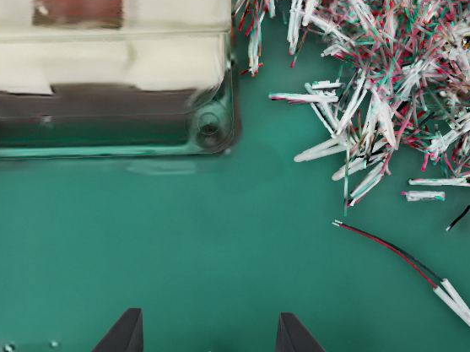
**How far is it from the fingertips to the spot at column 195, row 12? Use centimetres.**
10.0 centimetres

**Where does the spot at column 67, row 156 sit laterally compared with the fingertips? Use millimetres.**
left: 57 millimetres

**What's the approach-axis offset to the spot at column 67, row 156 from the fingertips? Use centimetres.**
9.0 centimetres

